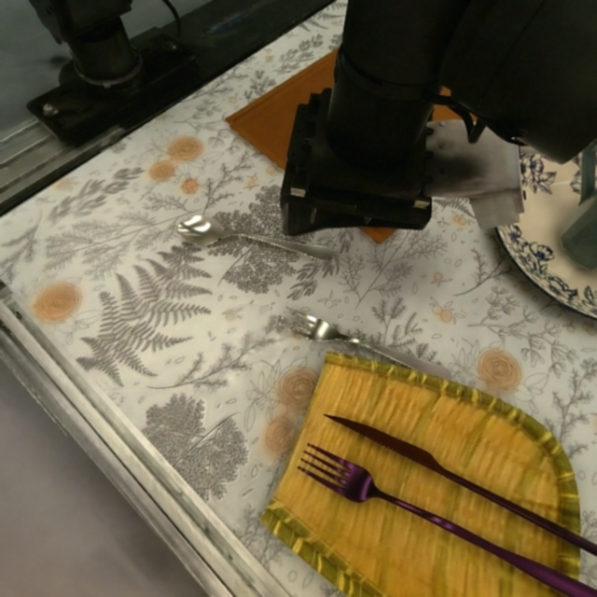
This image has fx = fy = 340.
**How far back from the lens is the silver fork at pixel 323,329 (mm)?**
about 316 mm

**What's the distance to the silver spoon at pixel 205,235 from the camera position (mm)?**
about 350 mm

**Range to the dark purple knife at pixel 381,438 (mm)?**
about 262 mm

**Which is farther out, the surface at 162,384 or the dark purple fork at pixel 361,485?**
the surface at 162,384

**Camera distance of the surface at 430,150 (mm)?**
about 218 mm

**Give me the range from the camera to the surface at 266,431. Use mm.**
about 282 mm

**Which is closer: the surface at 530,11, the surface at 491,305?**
the surface at 530,11

